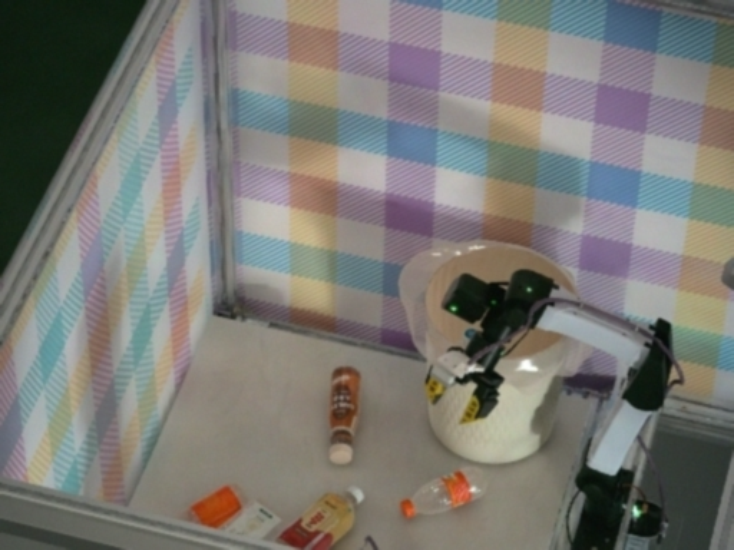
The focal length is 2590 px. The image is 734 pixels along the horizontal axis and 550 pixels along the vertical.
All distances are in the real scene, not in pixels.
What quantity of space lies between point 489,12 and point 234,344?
89.6 cm

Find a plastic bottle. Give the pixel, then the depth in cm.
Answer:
(316, 536), 432.7 cm

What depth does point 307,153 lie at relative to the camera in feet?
14.726

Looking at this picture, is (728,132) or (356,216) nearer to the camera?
(728,132)

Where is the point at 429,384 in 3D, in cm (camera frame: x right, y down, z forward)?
(10.1, 17.8, 419.8)

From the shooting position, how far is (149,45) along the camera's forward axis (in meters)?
3.863

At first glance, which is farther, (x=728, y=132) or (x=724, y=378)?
(x=724, y=378)

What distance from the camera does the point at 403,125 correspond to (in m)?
4.374

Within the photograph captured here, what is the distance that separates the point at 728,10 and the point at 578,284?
0.724 meters

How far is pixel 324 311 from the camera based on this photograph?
477.1cm

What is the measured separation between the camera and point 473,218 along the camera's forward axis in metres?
4.488

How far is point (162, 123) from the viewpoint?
13.648 ft

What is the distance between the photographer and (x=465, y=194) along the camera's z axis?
4451 mm

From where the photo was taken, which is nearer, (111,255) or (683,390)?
(111,255)

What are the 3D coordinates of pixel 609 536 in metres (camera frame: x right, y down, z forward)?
(0.413, 0.445, 4.406)

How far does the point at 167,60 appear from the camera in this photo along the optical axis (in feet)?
13.463

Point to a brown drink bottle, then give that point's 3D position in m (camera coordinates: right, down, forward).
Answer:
(341, 427), at (-0.044, 0.266, 4.515)

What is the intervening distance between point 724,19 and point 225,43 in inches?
33.52

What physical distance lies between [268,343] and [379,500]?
411mm
